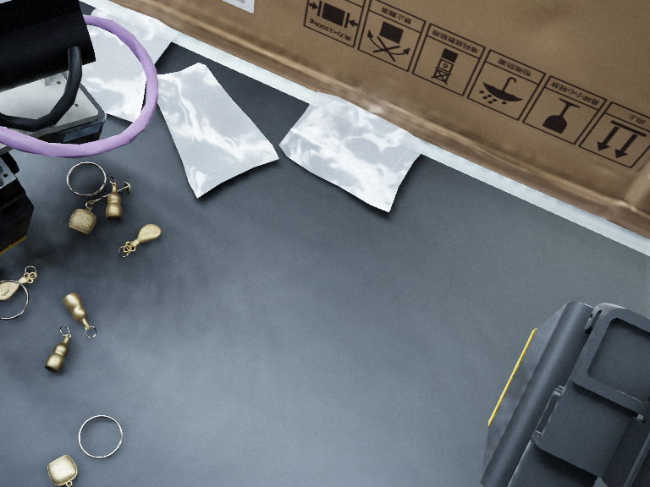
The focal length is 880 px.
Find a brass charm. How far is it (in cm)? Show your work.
Position in the image: (146, 232)
Opposite edges: (117, 251), (159, 227)
Size in pixels = sqrt((159 - 117)^2 + (251 - 227)^2) = 48 px
Real size ≈ 3.4 cm
Depth = focal length * real size / size in pixels = 880 * 3.4 / 48 = 62.3 cm
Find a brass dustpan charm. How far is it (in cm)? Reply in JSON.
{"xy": [86, 224], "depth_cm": 62.4}
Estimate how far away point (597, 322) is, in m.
0.234
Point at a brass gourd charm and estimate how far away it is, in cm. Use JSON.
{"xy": [113, 199], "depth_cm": 62.8}
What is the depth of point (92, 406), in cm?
58.0
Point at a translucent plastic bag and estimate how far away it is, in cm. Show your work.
Position in the image: (211, 117)
Opposite edges: (185, 69), (236, 175)
Size in pixels = sqrt((236 - 185)^2 + (175 - 69)^2) = 118 px
Real size ≈ 8.9 cm
Depth = focal length * real size / size in pixels = 880 * 8.9 / 118 = 66.4 cm
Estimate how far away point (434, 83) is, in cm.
62.4
